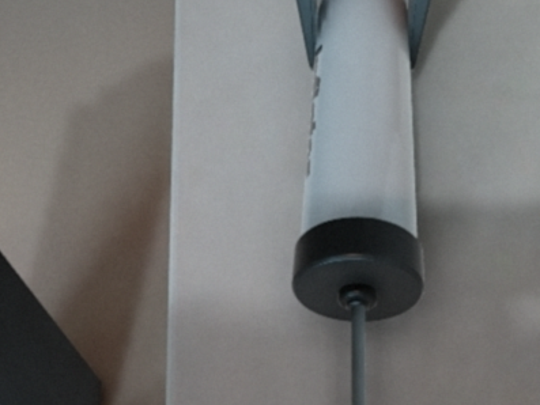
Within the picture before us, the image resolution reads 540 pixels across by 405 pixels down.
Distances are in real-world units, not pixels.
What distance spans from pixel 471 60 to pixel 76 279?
0.961 m

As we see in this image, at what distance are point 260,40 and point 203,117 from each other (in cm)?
4.7

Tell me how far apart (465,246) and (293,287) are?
0.210 feet

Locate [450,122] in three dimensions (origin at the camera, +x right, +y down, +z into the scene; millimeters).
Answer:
(68, -30, 260)

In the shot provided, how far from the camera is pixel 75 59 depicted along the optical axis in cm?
144.1

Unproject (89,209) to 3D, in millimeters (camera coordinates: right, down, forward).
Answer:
(-295, 12, 1221)

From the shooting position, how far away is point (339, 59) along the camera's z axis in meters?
0.236

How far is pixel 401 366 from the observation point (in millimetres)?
207

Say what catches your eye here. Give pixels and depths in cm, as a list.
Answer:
- air pump (362,275): 19.2 cm

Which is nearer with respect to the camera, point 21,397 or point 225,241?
point 225,241

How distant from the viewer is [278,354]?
0.214 meters

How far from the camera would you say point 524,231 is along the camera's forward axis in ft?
0.752

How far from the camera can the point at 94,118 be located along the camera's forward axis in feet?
4.403

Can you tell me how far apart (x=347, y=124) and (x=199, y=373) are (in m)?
0.086

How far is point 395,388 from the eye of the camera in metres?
0.204

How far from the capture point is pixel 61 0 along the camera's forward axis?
1552mm
